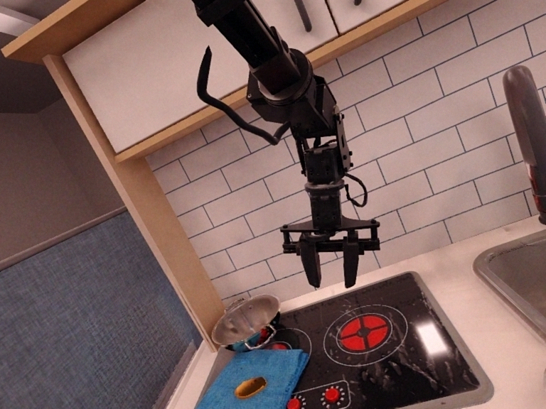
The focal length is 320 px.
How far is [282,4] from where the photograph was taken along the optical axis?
1.076 ft

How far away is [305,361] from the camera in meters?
0.332

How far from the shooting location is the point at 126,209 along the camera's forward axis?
22.29 inches

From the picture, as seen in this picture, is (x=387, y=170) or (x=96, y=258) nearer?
(x=387, y=170)

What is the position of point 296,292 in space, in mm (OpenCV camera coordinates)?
(35, 133, 481)

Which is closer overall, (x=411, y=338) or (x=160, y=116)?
(x=411, y=338)

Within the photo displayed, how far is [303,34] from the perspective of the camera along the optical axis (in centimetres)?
33.2

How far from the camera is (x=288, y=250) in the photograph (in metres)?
0.340

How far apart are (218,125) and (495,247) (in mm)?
374

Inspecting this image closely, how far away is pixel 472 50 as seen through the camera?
369 mm

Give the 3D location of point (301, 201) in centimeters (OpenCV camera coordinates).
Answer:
(3.9, -0.4, 44.3)

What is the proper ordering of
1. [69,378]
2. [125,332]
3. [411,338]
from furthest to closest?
[125,332] > [69,378] > [411,338]

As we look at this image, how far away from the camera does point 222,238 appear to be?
474 mm

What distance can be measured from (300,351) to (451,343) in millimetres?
148

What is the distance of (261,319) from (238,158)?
228mm

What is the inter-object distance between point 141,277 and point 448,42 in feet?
1.817

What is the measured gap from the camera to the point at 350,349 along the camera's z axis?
32.3cm
